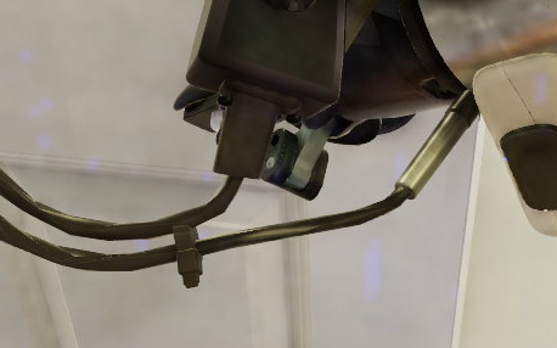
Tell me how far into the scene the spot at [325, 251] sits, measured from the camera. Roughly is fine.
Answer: 48 centimeters
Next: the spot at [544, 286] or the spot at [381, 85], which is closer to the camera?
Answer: the spot at [381, 85]
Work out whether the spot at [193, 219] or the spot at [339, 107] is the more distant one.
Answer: the spot at [339, 107]
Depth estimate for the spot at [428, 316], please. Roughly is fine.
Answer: 49 centimeters
